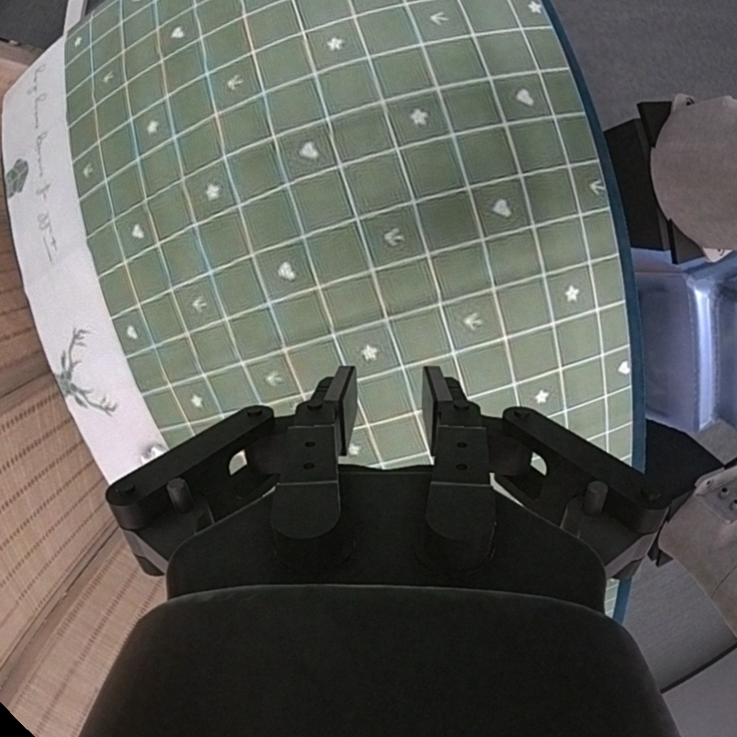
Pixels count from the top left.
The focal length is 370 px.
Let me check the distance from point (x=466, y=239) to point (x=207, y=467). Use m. 0.276
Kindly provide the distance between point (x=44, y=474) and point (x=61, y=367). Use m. 0.288
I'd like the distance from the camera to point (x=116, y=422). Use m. 0.394
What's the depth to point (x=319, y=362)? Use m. 0.344
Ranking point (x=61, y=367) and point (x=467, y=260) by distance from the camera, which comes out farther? point (x=61, y=367)
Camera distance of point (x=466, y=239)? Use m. 0.296
